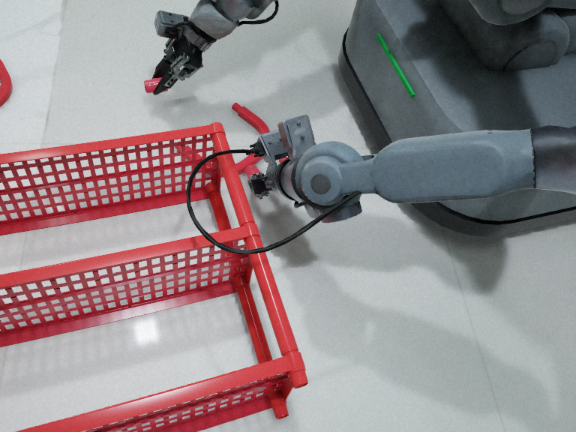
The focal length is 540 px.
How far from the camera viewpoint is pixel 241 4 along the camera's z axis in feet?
3.017

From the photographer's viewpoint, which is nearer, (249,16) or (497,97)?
(497,97)

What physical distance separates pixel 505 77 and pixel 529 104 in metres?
0.064

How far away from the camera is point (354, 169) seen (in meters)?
0.673

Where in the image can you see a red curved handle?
(244,115)

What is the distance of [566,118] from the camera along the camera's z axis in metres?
0.874

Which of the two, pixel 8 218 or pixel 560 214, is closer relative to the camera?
pixel 8 218

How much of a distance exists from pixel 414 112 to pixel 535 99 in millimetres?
192

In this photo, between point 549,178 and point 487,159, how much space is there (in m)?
0.071

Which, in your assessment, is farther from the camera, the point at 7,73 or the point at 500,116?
the point at 7,73

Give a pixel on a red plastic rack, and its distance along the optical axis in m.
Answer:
[58, 326], 0.821 m

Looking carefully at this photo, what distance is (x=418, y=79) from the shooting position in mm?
915

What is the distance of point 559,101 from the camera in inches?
35.02

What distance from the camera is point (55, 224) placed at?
36.02 inches

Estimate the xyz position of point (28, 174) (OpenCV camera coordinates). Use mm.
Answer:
(-391, -63, 819)

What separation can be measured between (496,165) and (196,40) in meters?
0.588

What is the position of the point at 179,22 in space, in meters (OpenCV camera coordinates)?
(-0.183, -0.326, 0.919)

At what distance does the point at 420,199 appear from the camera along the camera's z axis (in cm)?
65.1

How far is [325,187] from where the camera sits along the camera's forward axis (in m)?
0.685
